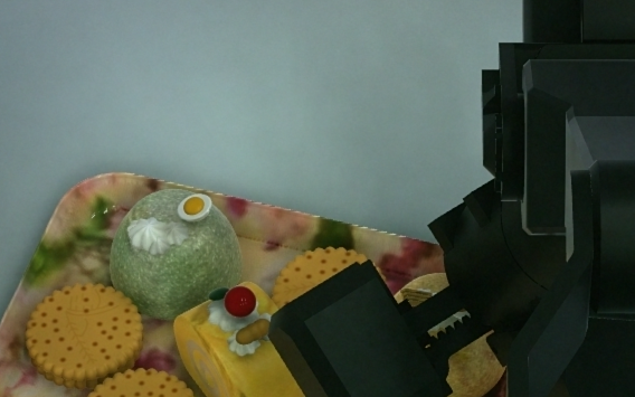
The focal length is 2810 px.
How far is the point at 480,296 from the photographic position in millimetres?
1031

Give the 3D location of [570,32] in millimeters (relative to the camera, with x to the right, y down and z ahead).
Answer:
(87, -57, 962)

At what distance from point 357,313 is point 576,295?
33.1 cm

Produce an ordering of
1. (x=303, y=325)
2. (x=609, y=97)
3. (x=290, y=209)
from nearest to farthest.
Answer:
(x=609, y=97)
(x=303, y=325)
(x=290, y=209)

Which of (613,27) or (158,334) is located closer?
(613,27)

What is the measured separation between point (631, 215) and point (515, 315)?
32.4 centimetres

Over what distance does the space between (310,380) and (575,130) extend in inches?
9.57

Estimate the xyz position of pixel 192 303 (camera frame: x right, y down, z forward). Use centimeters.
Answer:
(-5.2, 4.4, 117.3)

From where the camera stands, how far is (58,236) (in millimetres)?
1202

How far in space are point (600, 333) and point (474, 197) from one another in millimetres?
71

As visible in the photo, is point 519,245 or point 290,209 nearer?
point 519,245

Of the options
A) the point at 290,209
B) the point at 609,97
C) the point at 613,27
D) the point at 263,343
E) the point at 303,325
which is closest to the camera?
the point at 609,97

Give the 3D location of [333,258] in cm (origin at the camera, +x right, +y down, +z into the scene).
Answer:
(0.7, 2.5, 118.5)

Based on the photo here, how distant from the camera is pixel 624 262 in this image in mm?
706

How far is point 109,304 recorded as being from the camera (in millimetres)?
1174

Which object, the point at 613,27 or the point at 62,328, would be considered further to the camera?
the point at 62,328

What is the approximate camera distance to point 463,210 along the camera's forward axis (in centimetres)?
104.4

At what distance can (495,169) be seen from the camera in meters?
0.901

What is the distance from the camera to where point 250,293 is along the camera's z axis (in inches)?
43.93

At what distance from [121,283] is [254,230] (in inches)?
2.58

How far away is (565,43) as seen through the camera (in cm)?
95.0

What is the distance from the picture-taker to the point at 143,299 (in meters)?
1.174

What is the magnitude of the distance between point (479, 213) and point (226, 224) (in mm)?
202
